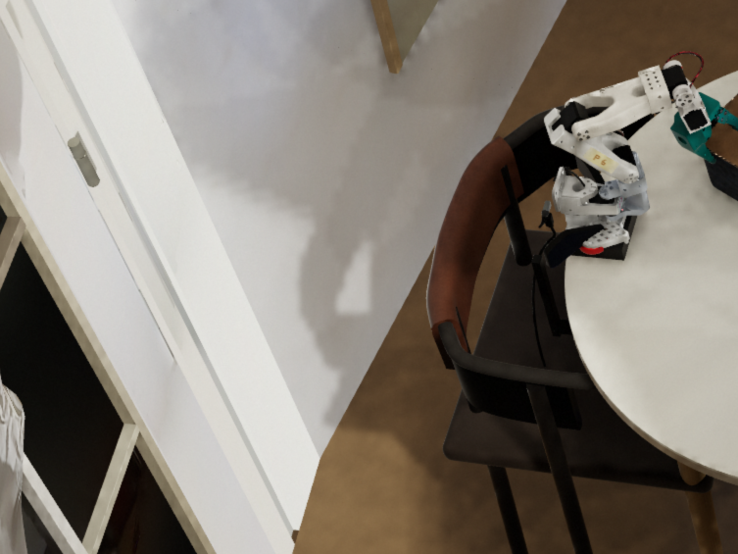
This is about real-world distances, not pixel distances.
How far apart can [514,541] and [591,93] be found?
938 millimetres

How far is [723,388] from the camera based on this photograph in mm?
2931

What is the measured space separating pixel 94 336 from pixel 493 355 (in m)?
0.64

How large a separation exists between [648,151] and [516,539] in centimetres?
73.6

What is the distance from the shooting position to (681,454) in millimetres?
2886

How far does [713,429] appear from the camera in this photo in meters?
2.90

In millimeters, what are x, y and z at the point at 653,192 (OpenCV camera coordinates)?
(391, -116, 3156)

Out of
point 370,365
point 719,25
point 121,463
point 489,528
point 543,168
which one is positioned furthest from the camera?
point 719,25

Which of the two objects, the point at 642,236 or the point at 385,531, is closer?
the point at 642,236

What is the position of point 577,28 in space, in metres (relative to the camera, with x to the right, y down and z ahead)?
(0.400, -0.475, 4.405)

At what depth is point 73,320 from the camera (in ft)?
9.95

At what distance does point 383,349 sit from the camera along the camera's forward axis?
4.04 metres

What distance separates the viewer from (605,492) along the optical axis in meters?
3.75

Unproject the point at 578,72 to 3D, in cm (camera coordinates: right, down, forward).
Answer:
(39.6, -38.6, 433.6)

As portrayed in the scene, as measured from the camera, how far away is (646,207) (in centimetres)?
307.4

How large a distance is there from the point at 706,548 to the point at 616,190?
0.60m

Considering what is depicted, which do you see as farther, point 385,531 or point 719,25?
point 719,25

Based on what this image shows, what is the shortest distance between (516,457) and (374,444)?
665 millimetres

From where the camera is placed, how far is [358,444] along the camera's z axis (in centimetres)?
392.6

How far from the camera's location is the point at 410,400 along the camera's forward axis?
155.80 inches

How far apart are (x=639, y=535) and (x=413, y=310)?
639 mm

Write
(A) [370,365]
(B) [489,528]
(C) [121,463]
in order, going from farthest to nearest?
1. (A) [370,365]
2. (B) [489,528]
3. (C) [121,463]

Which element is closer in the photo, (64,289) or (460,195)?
(64,289)
